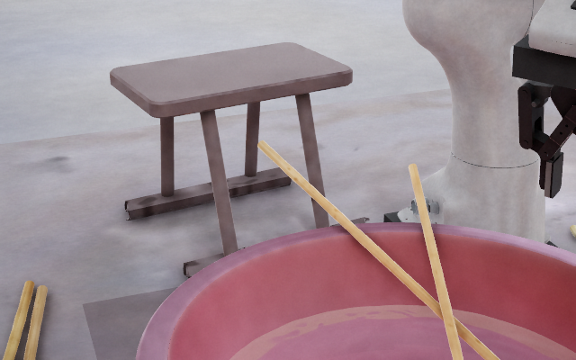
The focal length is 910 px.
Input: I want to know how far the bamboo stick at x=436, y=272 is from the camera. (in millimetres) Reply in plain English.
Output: Roughly 926 millimeters from the viewpoint.
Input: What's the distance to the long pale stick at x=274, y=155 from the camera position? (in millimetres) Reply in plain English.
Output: Depth: 1045 millimeters.
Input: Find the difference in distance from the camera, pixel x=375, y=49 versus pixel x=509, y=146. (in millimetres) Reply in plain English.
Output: By about 1162 millimeters.
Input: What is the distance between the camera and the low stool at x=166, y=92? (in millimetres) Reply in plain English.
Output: Its depth is about 1165 millimeters.
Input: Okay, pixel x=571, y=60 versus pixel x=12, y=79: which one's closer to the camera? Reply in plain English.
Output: Pixel x=571, y=60 is closer.
